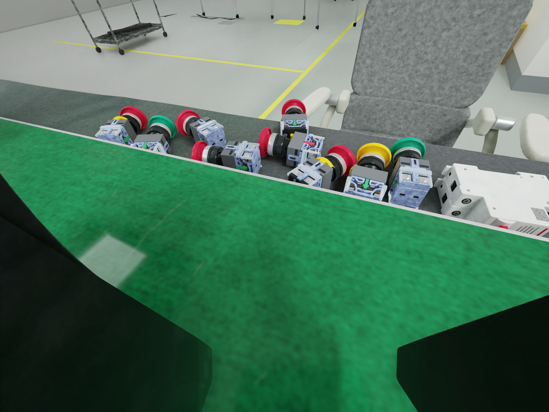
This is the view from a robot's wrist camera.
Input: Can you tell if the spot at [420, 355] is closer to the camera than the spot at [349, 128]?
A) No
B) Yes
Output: B)
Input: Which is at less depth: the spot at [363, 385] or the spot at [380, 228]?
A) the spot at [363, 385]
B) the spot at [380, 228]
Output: A)
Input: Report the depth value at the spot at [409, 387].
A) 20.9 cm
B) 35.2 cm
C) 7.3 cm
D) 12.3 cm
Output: C)
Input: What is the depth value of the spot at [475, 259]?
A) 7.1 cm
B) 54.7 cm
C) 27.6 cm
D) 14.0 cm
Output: D)
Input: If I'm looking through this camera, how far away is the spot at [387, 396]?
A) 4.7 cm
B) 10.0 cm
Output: B)
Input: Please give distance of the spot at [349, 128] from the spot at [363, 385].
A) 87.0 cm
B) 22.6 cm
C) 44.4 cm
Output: A)
